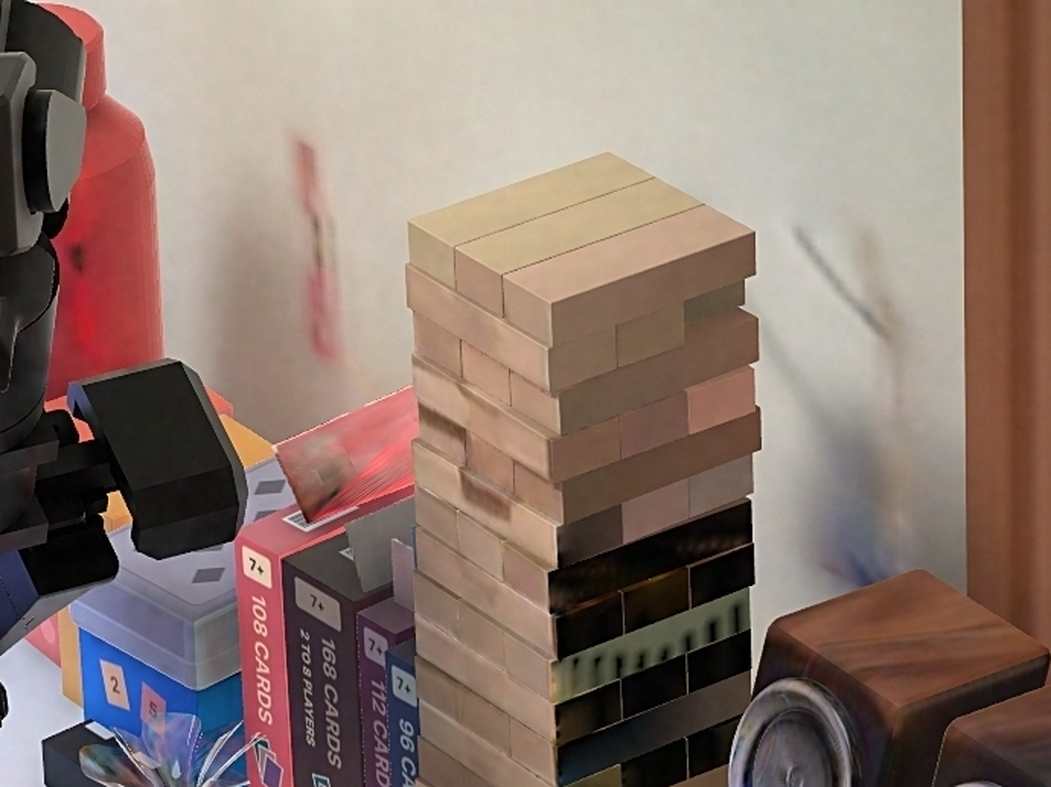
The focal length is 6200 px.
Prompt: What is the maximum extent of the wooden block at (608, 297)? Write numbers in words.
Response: Eight centimetres.

